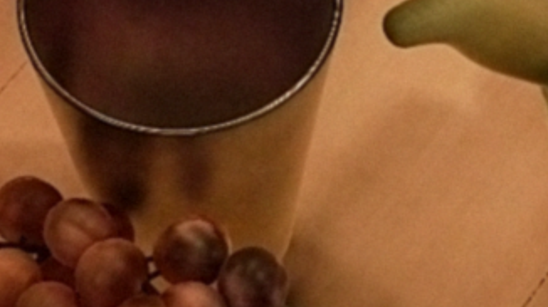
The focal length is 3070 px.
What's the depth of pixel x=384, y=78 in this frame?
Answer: 0.823 m.
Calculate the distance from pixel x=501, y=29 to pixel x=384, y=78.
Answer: 0.144 m.
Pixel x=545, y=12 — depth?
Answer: 0.689 m.
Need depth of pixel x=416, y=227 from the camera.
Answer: 0.798 m.
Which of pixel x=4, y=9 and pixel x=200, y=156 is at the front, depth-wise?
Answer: Pixel x=200, y=156.
